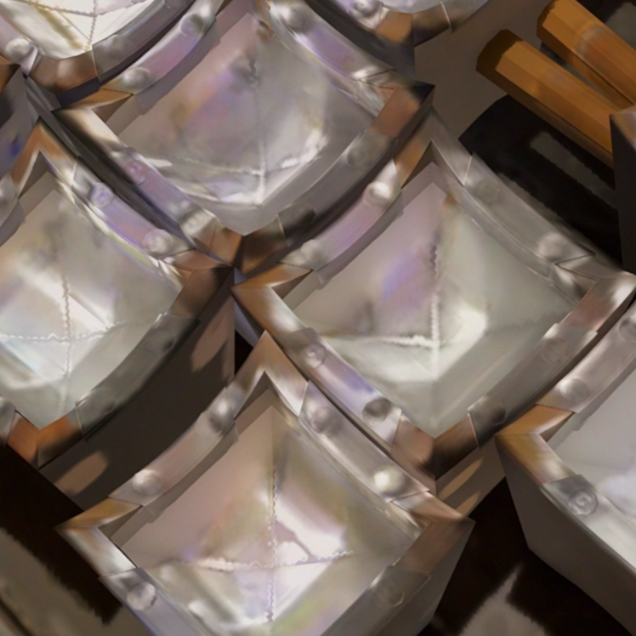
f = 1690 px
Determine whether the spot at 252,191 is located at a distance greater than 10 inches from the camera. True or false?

True.

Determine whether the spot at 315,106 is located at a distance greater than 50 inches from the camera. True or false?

False.

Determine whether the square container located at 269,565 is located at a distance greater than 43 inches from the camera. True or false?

False.

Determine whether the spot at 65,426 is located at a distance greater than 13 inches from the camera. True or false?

True.

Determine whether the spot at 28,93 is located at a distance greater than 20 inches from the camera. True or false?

True.

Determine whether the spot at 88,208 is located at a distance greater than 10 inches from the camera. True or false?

True.

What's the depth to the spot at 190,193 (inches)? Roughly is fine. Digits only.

23

